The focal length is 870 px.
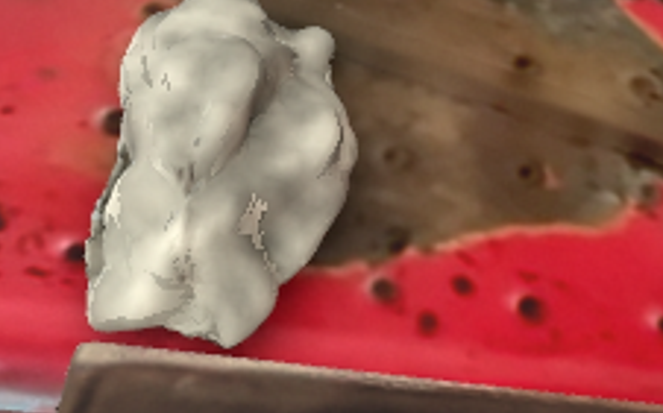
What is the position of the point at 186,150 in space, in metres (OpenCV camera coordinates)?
(-0.037, -0.014, 0.233)

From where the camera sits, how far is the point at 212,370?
0.161m

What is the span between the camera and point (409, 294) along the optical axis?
0.241 meters

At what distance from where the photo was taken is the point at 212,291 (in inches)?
8.78

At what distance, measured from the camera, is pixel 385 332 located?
0.768 feet

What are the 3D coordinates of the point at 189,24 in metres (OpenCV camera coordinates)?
(-0.040, -0.052, 0.259)

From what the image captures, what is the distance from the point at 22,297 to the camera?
23.2cm

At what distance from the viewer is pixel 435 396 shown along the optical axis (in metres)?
0.161

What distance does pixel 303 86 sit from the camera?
0.264 m

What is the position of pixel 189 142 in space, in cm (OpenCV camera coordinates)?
(-3.7, -1.7, 23.5)

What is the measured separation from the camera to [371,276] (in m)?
0.243

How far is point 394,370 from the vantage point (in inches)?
8.99
